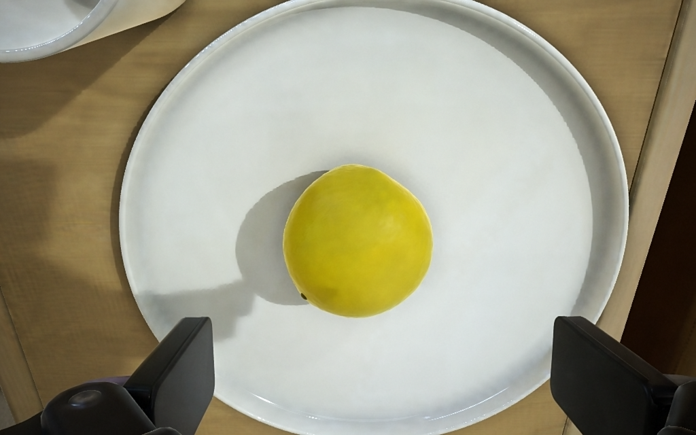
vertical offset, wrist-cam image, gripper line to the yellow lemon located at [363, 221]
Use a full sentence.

The gripper's vertical error to the yellow lemon located at [363, 221], expressed in its own frame, is 2.0cm up.

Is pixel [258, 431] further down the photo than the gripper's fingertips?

Yes.

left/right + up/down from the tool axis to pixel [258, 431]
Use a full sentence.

To face pixel [258, 431] head-on, the hand should translate 7.2cm left and 14.9cm down.

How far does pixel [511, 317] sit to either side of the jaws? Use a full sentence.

The sideways correction needed to align the end effector with pixel [511, 317] is 9.0cm right.

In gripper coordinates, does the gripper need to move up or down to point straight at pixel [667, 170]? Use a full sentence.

For pointing at pixel [667, 170], the required vertical shift in the gripper frame is up.

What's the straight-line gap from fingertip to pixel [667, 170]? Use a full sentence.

Measured from the fingertips, pixel [667, 170] is 20.6cm away.

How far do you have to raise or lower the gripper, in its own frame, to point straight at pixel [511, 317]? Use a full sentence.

The up/down move of the end effector in its own frame that lines it up with pixel [511, 317] is 5.3cm down.

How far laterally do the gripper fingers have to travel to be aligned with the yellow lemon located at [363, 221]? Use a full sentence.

Measured left/right from the fingertips, the yellow lemon located at [363, 221] sits 0.3cm left.

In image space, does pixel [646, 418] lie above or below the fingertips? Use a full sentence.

In the image, pixel [646, 418] is below the fingertips.

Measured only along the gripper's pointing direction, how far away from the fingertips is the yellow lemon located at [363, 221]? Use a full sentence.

Only counting the approach direction, the yellow lemon located at [363, 221] is forward of the fingertip plane by 6.7cm.

